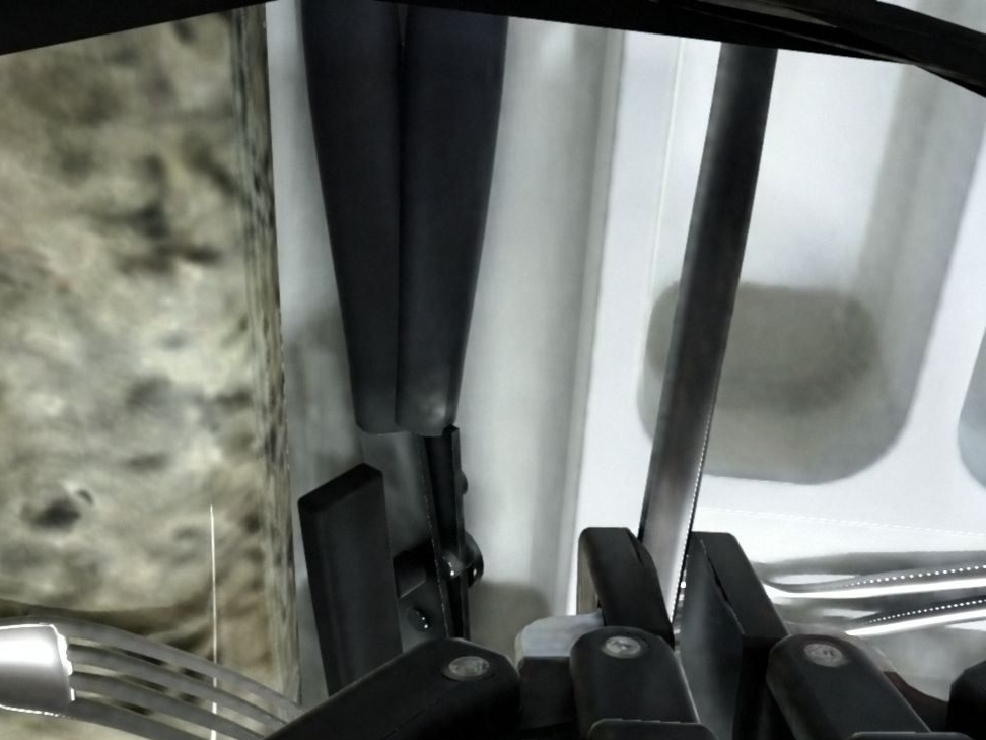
Q: Straight-line distance, gripper fingertips to the table fork at (x=44, y=666)?
[A] 86.8 centimetres
[B] 42.9 centimetres
[C] 21.2 centimetres
[D] 10.5 centimetres
A: D
Q: how far should the hand go to the side and up or down to be in front of the small metal utensil at (x=876, y=585)
[A] left 7.6 centimetres / up 4.9 centimetres
[B] left 7.6 centimetres / down 4.9 centimetres
[C] right 7.6 centimetres / down 4.9 centimetres
[D] right 7.6 centimetres / up 4.9 centimetres
A: C
Q: how much do we translate the arm in the plane normal to the approach direction to target the black handled utensil at (x=370, y=92)
[A] left 5.0 centimetres / up 7.4 centimetres
[B] left 5.0 centimetres / down 7.4 centimetres
[C] right 5.0 centimetres / up 7.4 centimetres
[D] right 5.0 centimetres / down 7.4 centimetres
A: A
Q: Determine the axial distance between the fingertips and the small metal utensil at (x=876, y=585).
[A] 37.7 centimetres
[B] 19.7 centimetres
[C] 10.3 centimetres
[D] 5.4 centimetres
A: C
Q: Is the black handled utensil at (x=370, y=92) still farther away than 10 centimetres along the line the tool tip is pointing?
[A] Yes
[B] No
A: B
